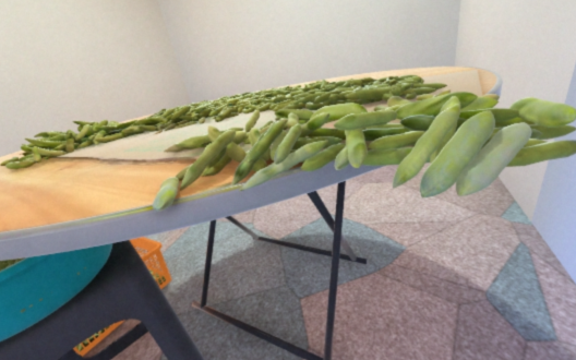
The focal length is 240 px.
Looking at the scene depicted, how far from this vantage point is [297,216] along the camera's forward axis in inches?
57.53

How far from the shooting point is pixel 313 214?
145.3 centimetres

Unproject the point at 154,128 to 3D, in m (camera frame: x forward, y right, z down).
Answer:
(0.462, -0.263, -0.102)

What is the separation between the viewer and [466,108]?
171 millimetres

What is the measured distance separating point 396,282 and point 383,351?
27.6cm

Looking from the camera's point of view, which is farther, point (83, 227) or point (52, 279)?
point (52, 279)

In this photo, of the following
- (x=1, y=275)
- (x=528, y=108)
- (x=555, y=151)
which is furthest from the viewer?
(x=1, y=275)

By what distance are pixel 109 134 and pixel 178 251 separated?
1052 millimetres

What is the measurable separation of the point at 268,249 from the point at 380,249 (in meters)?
0.53

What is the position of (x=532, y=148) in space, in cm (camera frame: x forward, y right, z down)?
(11.5, 11.3, -1.4)

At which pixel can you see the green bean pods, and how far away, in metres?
[468,135], 0.114 metres

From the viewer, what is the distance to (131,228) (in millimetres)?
152

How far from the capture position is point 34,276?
1.084ft

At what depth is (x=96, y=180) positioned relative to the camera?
9.08 inches

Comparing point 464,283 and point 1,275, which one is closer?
point 1,275

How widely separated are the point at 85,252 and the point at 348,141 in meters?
0.48

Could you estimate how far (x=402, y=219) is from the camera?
1.27m

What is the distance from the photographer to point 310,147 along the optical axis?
15.6 centimetres

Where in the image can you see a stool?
(119, 288)
